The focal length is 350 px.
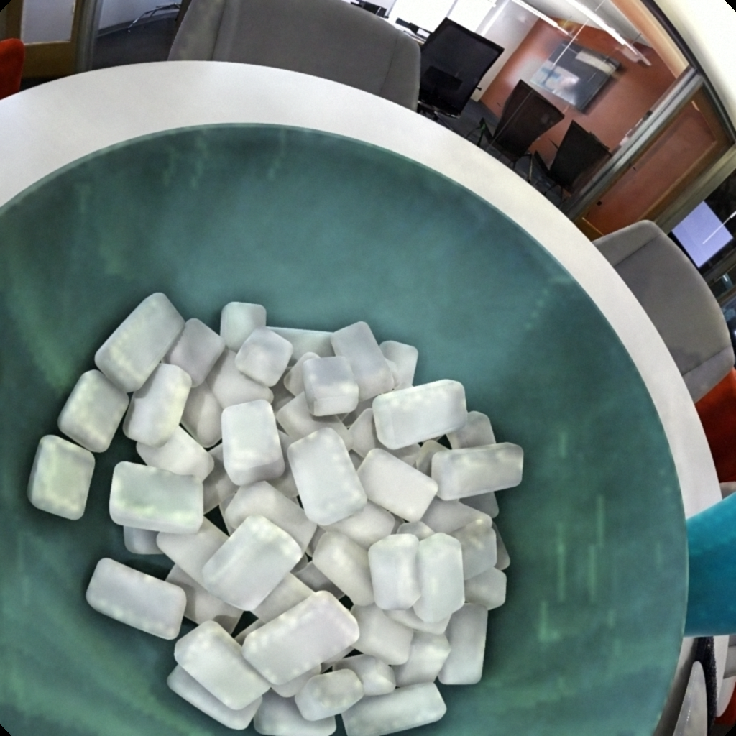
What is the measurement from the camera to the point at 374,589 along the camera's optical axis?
0.217 feet

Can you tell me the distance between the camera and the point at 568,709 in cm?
5.0

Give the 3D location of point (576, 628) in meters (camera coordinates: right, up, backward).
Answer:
(0.062, -0.077, -0.071)

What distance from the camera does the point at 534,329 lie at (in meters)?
0.109

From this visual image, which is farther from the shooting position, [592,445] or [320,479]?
[592,445]

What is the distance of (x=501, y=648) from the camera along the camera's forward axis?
79 mm

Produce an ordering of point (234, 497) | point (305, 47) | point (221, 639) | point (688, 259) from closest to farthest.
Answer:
point (221, 639), point (234, 497), point (305, 47), point (688, 259)

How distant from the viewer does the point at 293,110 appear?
23.3 centimetres

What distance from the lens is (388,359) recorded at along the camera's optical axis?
0.367 ft

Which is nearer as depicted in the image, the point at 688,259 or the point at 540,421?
the point at 540,421

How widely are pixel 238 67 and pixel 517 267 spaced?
0.371 metres

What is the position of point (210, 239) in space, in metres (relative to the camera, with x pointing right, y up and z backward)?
(-0.042, 0.034, -0.083)

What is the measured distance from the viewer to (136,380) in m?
0.064

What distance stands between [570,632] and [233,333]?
0.132 metres

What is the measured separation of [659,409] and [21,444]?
409 mm

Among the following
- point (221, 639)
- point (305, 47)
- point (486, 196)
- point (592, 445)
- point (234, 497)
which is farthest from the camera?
point (305, 47)

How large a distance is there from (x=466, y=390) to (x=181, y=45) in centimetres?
76.7

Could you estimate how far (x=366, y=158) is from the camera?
0.084 m

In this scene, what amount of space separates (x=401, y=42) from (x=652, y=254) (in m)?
0.914

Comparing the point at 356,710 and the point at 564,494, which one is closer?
the point at 356,710

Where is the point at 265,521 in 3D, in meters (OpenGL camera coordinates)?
(-0.019, -0.029, -0.060)

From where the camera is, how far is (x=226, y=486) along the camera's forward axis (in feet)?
0.256

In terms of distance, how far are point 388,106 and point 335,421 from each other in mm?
408
